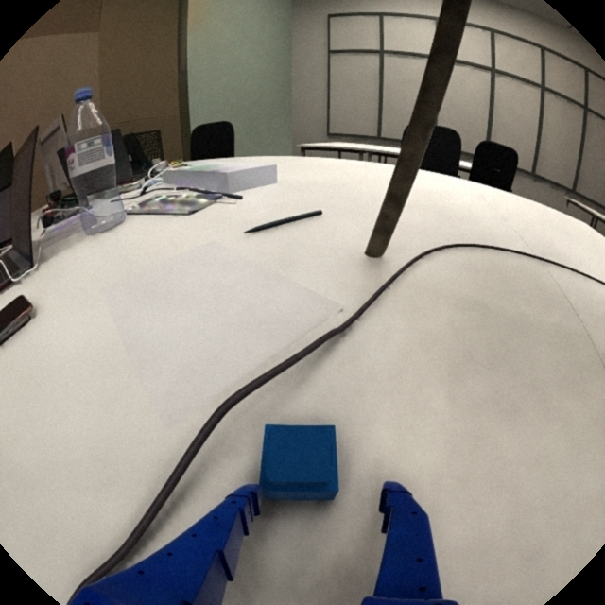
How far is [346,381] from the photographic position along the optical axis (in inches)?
6.10

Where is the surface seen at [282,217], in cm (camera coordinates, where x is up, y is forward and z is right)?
(13.2, 40.1, -3.2)

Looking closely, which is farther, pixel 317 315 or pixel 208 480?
pixel 317 315

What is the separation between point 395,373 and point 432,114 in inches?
7.99

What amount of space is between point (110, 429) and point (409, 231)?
412 mm

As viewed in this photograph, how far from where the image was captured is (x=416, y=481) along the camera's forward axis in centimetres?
10.1

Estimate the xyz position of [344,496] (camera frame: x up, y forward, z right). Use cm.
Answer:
(-8.9, 9.9, 1.9)

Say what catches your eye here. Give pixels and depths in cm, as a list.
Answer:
- blue block (285,467): 9.1 cm
- pen (272,224): 36.0 cm
- water bottle (98,202): 37.4 cm
- phone (9,317): 17.4 cm
- black cable (137,533): 6.6 cm

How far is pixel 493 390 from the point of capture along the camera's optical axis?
5.49 inches

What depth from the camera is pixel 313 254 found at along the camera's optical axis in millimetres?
293

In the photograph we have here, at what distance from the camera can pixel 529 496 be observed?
77 mm

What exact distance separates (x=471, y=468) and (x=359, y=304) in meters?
0.150

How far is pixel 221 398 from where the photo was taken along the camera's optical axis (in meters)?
0.144

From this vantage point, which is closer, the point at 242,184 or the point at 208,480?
the point at 208,480

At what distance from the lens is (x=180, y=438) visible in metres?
0.120

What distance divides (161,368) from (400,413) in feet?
0.505

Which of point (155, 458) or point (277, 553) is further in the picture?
point (155, 458)

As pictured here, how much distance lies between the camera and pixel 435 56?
4.86 inches
